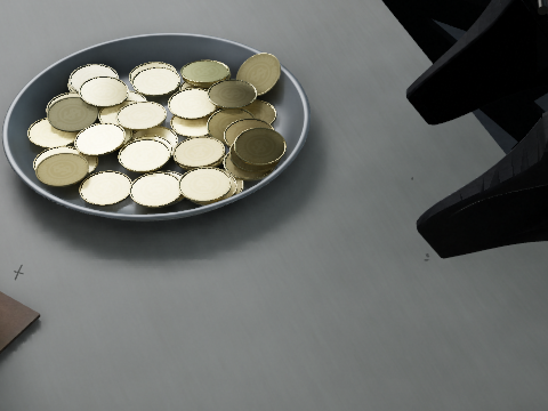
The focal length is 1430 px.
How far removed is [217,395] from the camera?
778mm

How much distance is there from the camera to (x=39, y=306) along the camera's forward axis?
836mm

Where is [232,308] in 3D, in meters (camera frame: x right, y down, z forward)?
(-0.024, 0.060, 0.829)

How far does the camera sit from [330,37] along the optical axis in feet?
3.409

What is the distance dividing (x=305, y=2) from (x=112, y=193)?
0.840 feet

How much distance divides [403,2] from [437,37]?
1.64 inches

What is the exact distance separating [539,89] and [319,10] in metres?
0.235

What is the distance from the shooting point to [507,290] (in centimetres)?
83.2

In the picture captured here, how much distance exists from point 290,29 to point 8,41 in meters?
0.205

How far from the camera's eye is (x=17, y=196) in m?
0.912

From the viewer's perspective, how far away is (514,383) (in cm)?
77.7

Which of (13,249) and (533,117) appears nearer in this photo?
(13,249)

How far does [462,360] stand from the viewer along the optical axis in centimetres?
79.2

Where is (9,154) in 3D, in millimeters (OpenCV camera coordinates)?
(-168, -32, 916)

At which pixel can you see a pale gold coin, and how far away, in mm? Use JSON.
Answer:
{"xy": [105, 114], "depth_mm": 963}

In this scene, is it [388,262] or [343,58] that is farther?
[343,58]

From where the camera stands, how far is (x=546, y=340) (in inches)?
31.52

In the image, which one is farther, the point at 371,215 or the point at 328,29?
the point at 328,29
